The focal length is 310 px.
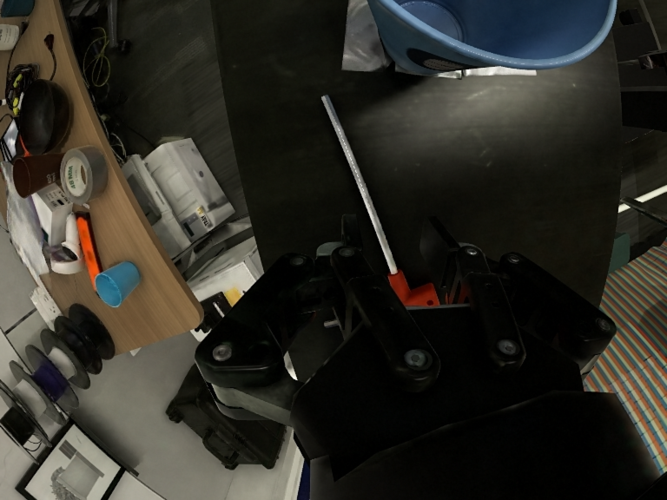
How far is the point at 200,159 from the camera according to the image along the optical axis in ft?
3.834

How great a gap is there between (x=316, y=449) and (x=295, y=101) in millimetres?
200

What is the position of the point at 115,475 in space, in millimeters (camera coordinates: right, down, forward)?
(-711, 734, 639)

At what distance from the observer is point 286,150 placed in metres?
0.208

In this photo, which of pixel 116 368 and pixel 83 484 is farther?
pixel 116 368

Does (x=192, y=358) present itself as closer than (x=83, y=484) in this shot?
No

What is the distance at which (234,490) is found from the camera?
1045 mm

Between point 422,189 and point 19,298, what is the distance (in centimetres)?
114.7

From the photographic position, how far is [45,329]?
53.6cm

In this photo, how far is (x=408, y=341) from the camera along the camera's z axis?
0.238 feet

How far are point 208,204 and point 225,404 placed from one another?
115.8 centimetres

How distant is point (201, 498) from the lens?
913 mm

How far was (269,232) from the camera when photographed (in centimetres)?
23.4

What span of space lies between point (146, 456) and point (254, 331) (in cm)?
123.8

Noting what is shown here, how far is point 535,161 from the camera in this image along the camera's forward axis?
189 mm

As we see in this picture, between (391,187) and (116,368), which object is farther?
(116,368)

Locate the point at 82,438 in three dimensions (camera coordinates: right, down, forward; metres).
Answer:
(-0.779, 0.587, 0.610)
